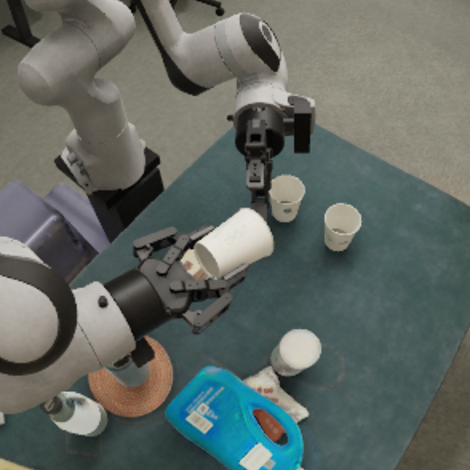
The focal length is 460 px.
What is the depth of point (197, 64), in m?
0.69
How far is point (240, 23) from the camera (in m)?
0.66
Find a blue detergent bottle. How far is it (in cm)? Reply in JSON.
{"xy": [224, 406], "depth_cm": 65.8}
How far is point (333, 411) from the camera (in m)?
0.73
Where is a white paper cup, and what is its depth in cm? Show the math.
Location: (240, 248)
Edges: (198, 260), (268, 225)
Size in pixels = sqrt((268 - 198)^2 + (260 - 225)^2) = 78 px
Actual size: about 10.1 cm
Depth = focal length * actual size / size in pixels = 460 * 10.1 / 78 = 59.6 cm
